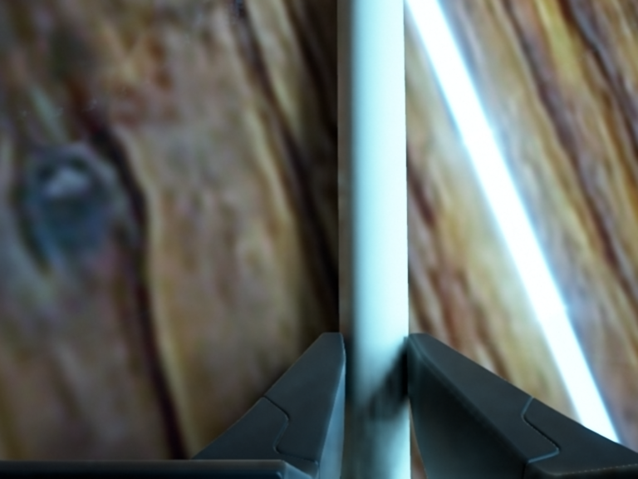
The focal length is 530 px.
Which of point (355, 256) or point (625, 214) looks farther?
point (625, 214)

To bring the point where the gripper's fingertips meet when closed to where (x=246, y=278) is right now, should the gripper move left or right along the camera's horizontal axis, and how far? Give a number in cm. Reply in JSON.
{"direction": "left", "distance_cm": 2.7}

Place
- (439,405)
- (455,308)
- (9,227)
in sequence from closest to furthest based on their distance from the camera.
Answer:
(439,405) → (9,227) → (455,308)

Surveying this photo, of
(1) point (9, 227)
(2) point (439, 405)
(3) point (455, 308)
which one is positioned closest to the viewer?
(2) point (439, 405)

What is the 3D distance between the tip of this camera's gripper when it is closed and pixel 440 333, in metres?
0.026

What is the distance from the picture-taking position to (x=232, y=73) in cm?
12.3

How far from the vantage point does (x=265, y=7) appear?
0.415 ft

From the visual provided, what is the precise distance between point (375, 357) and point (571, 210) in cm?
7.6

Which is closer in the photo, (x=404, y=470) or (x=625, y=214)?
(x=404, y=470)

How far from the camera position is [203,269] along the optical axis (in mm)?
116

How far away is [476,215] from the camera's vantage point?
0.135m

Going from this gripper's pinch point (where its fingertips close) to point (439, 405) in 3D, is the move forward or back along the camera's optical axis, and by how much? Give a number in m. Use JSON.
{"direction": "back", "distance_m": 0.026}

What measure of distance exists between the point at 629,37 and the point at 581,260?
69 mm

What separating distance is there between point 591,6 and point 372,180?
97 millimetres

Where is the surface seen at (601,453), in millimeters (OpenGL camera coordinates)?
(33, -25, -62)

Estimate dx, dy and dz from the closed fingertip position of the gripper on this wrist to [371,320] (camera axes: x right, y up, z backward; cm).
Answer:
(0.0, 0.9, 0.6)

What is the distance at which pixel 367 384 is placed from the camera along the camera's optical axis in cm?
10.5

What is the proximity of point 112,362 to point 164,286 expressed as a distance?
0.062 ft

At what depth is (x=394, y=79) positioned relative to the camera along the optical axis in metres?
0.113

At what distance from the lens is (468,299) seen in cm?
13.2

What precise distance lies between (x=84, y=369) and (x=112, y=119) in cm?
5.3

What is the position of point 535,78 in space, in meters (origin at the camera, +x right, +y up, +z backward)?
(0.060, 0.044, -0.145)

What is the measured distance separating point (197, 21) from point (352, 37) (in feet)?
0.121

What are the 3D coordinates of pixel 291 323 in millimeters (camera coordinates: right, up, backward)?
(-6, -19, -120)

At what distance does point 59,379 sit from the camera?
0.350ft

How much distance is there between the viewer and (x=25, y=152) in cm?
10.9

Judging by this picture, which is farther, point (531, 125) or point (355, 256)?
point (531, 125)
